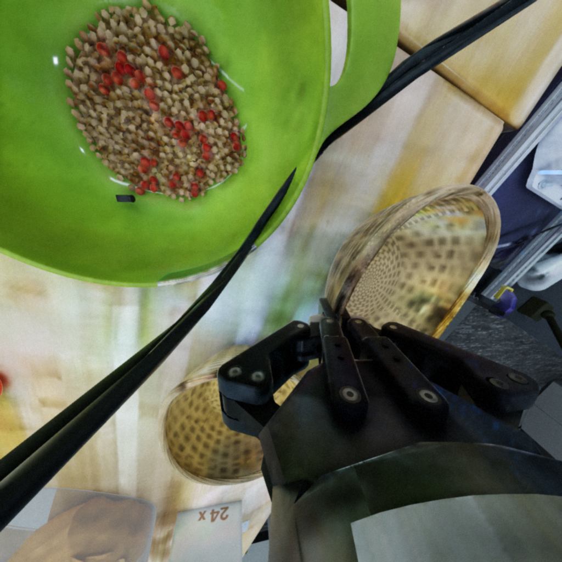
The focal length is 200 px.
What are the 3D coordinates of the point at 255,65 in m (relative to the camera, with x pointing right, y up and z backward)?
(-0.016, 0.138, -0.128)

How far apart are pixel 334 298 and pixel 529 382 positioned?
9.2 cm

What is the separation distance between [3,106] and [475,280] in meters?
0.36

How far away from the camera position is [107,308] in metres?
0.21

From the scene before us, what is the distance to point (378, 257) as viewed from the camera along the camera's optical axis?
0.21 metres

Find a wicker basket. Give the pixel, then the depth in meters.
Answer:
[395,275], 0.237 meters

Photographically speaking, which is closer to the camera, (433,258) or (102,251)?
(102,251)

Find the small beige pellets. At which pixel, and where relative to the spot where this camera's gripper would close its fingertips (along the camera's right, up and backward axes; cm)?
(142,97), offset (-13.2, 14.5, 3.5)

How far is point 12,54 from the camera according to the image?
0.361ft

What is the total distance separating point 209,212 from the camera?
0.543 ft

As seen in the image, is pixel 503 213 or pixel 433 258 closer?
pixel 433 258

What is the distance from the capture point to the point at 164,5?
0.12 meters

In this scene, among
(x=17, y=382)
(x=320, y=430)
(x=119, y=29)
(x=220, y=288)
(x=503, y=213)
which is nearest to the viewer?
(x=320, y=430)

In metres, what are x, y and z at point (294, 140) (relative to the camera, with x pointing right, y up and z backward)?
(0.008, 0.087, -0.125)

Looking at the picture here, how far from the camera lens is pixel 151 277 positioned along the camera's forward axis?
4.69 inches

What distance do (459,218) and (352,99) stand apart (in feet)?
0.42

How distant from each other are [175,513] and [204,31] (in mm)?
744

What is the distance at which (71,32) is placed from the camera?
118mm

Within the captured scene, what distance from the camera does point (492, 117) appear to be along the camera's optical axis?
7.59 inches
